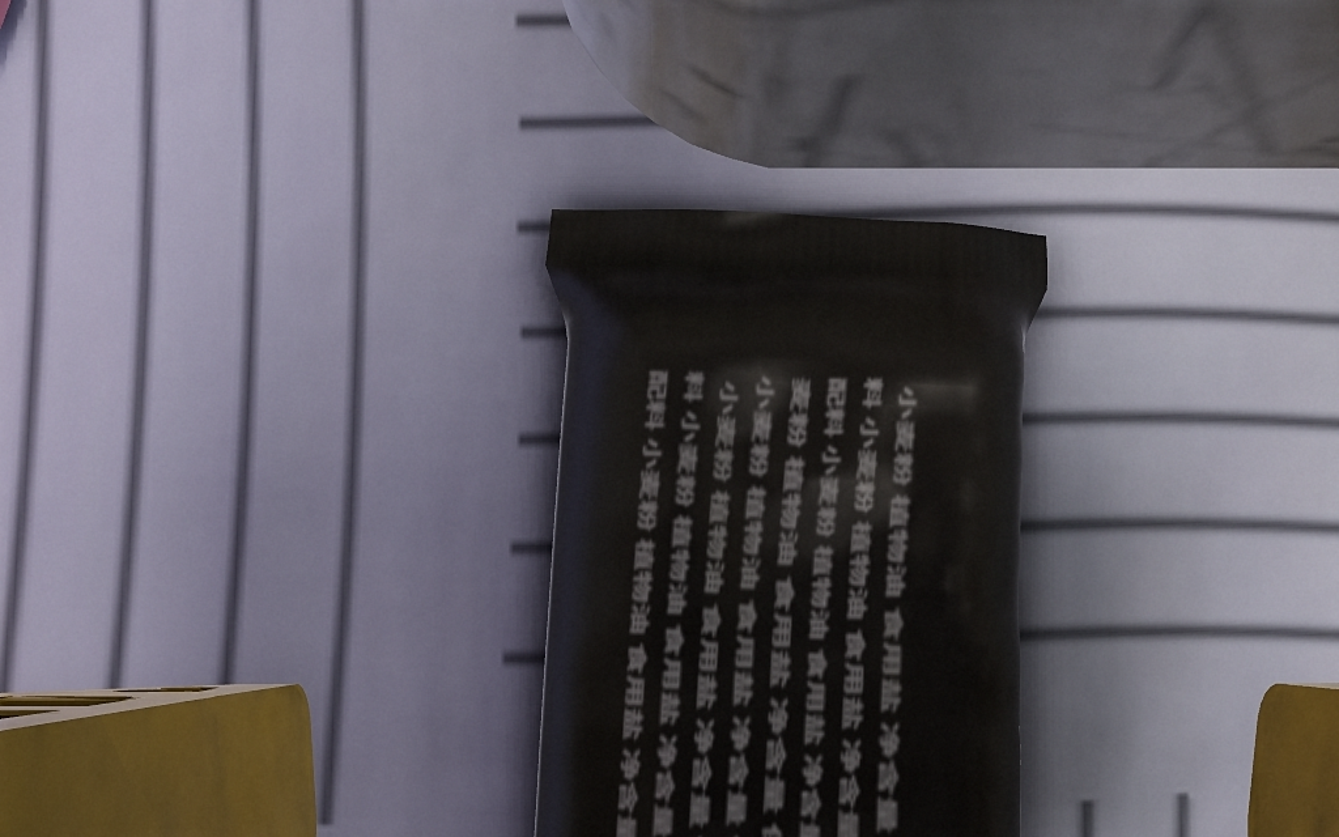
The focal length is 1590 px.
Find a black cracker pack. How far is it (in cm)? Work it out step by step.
Location: (861, 636)
Edge pixels: (554, 521), (1019, 530)
Span in pixels = √((1019 - 554)² + (530 - 521)²) = 465 px
Real span ≈ 5.1 cm
Distance from the camera = focal length × real span / span in pixels = 1590 × 5.1 / 465 = 17.4 cm
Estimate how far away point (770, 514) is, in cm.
17.6
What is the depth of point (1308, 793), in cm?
11.1
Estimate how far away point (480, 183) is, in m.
0.194
